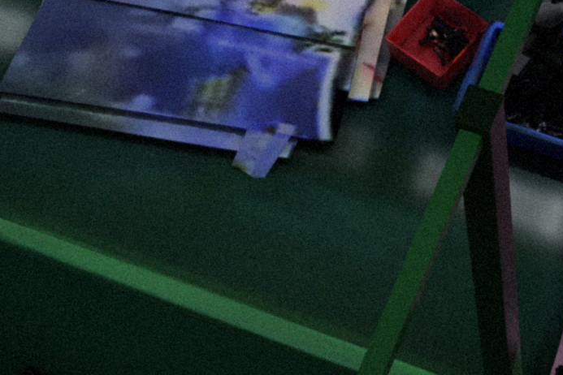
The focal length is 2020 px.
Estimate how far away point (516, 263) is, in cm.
308.7
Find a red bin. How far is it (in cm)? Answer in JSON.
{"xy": [402, 45], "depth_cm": 328.8}
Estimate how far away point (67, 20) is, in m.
3.354
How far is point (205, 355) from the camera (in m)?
3.074
